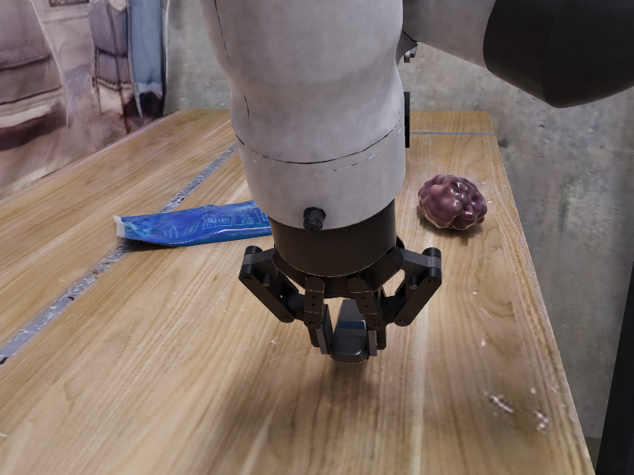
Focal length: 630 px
Question: Between pixel column 366, row 207 and the purple toy grapes at column 454, row 195, which is further from where the shot was taken?
[A] the purple toy grapes at column 454, row 195
[B] pixel column 366, row 207
Answer: [A] the purple toy grapes at column 454, row 195

Question: Need depth of pixel column 446, row 98 from the camera.
[A] 252.8 centimetres
[B] 143.7 centimetres
Answer: [B] 143.7 centimetres

Question: When you look at this photo, can you tell me which of the two, pixel column 368, row 369 or pixel column 94, row 234, is positioned farther away from the camera that took it?
[A] pixel column 368, row 369
[B] pixel column 94, row 234
Answer: [B] pixel column 94, row 234

Question: What depth does the camera see pixel column 185, row 230 at?
[A] 42.6 centimetres
[B] 76.7 centimetres
Answer: [B] 76.7 centimetres

Question: Could you estimate how far pixel column 196, row 428 is from the camera?
[A] 9.5 centimetres
[B] 44.6 centimetres
[C] 20.6 centimetres
Answer: [B] 44.6 centimetres

Question: Can you tell how far pixel column 465, row 152 is from the camera?
[A] 487.6 centimetres
[B] 110.1 centimetres
[C] 1026.2 centimetres
[D] 231.7 centimetres
Answer: [B] 110.1 centimetres

Question: How long would a straight line from the purple toy grapes at column 454, row 195 to pixel column 366, row 207 be?
[A] 43.7 centimetres
[B] 12.8 centimetres
[C] 23.6 centimetres
[D] 6.9 centimetres
Answer: [A] 43.7 centimetres

